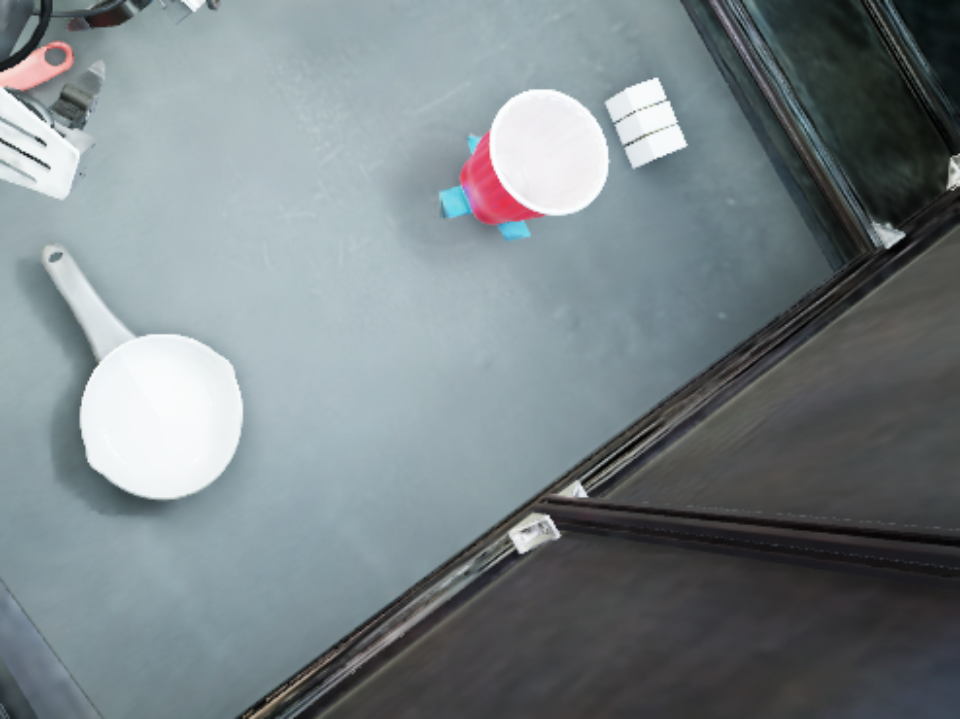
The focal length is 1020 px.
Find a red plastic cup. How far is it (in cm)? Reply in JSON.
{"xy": [554, 142], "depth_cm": 84.3}
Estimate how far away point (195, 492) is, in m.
0.74
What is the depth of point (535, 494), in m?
0.85
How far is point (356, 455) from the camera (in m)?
0.82
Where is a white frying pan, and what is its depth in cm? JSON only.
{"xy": [175, 432], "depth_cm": 77.6}
